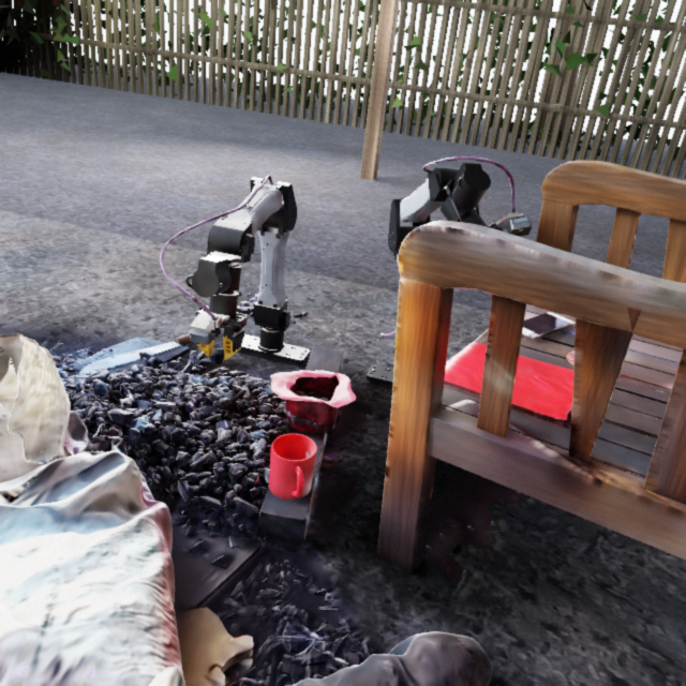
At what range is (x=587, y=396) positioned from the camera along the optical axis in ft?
2.74

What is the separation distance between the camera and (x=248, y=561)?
109.9 centimetres

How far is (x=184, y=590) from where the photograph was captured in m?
1.02

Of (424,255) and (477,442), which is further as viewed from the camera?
(477,442)

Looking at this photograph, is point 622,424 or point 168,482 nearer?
point 622,424

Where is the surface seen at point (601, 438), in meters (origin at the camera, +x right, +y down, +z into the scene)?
(0.372, 0.138, 0.939)

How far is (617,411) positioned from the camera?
3.296ft

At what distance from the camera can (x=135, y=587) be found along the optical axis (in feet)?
2.62

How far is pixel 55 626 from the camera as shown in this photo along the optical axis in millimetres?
713

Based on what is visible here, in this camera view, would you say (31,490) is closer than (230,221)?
Yes

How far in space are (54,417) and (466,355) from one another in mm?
673

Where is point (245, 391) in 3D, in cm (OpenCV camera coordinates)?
(-20.9, 10.5, 140.5)

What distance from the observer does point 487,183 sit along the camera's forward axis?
126.4 cm

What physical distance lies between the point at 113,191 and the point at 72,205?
0.28 m

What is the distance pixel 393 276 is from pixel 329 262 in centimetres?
24.8

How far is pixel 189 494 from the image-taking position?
115.1cm

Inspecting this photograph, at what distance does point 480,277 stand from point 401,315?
5.44 inches

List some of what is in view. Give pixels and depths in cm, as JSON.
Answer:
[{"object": "armchair", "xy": [576, 472], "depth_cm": 86.6}, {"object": "red mug", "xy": [291, 485], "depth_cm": 114.5}]
